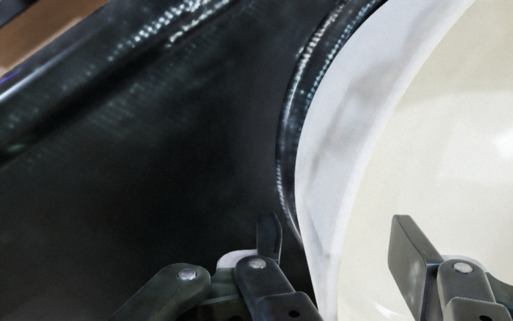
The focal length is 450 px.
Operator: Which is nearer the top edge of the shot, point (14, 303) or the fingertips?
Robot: the fingertips
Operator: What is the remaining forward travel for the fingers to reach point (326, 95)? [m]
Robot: 0.035
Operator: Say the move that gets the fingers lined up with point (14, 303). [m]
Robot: left: 0.162, then down: 0.070
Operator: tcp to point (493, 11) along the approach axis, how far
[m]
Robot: 0.079
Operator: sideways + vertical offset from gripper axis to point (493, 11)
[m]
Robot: right: 0.088, then up: 0.084
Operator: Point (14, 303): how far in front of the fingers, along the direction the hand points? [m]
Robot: 0.058
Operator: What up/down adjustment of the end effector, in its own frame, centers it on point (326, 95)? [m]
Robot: up: 0.048
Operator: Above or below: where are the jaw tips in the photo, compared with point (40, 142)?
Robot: below
